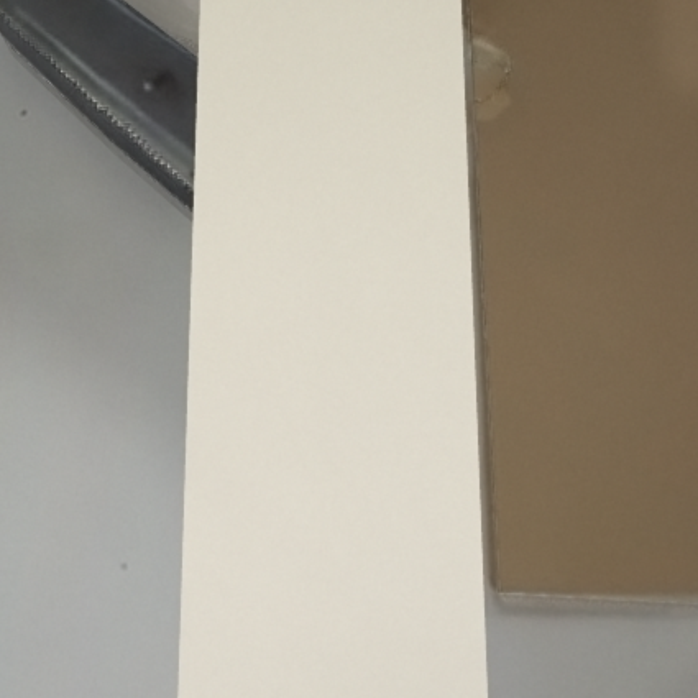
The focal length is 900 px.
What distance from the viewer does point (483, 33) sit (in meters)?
0.268

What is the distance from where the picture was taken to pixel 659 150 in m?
0.260

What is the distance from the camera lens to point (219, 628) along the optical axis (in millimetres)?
48

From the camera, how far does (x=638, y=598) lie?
8.86 inches

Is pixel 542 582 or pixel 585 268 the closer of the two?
pixel 542 582

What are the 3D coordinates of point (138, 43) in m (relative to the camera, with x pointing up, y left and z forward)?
(0.083, 0.058, 0.249)

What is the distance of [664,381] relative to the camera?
0.241m

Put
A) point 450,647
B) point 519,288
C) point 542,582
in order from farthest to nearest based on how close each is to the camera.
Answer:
point 519,288
point 542,582
point 450,647

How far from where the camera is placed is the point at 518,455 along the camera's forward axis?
0.234 meters

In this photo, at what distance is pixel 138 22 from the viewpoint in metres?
0.250

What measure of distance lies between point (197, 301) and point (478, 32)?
0.237m

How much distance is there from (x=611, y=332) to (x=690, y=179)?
2.00 inches

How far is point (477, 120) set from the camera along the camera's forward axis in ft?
0.853

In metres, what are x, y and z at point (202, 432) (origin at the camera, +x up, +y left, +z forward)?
(-0.005, 0.008, 0.051)

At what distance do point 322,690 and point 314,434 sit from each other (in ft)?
0.045

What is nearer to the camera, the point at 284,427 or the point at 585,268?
the point at 284,427

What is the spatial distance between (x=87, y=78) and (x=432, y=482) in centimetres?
22.4
